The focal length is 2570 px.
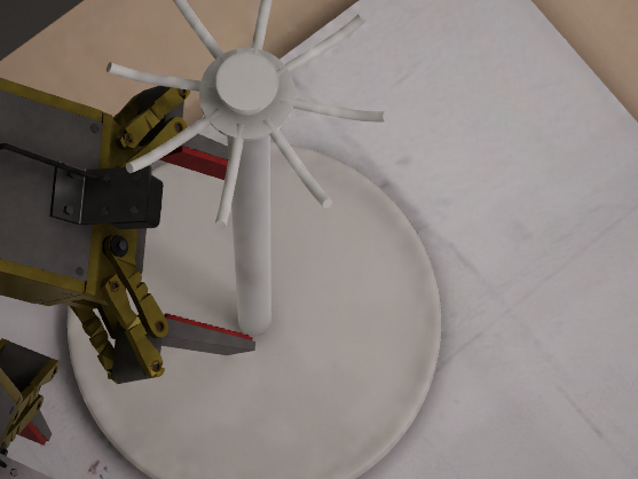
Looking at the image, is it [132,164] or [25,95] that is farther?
[25,95]

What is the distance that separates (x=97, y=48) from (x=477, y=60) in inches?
8.78

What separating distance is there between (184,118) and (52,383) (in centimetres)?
17.8

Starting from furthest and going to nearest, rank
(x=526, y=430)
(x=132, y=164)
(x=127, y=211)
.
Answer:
(x=526, y=430) → (x=127, y=211) → (x=132, y=164)

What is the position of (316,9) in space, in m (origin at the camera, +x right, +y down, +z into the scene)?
(-0.001, -0.136, 1.524)

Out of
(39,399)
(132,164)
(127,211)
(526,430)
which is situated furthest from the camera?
(526,430)

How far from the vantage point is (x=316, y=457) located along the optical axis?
56.05 inches

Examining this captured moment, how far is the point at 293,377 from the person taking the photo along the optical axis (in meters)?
1.436

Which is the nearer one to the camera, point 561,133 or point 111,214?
point 111,214

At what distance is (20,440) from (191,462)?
0.320ft

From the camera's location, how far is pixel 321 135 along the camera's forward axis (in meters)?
1.482

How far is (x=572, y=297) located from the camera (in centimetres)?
146.0

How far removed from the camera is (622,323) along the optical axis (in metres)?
1.457

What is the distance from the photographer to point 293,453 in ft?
4.672

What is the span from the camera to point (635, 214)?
147.3 cm

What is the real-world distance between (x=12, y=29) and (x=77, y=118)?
0.946m

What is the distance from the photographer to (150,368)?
124.3 cm

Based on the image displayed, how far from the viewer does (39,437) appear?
136.1 centimetres

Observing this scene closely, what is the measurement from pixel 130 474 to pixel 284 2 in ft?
0.981

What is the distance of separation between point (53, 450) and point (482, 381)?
24.3 cm

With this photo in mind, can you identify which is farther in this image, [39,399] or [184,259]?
[184,259]

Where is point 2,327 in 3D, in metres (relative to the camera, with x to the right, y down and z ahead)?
(-0.178, 0.049, 1.450)

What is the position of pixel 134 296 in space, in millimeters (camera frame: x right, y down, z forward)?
(-89, 27, 1244)
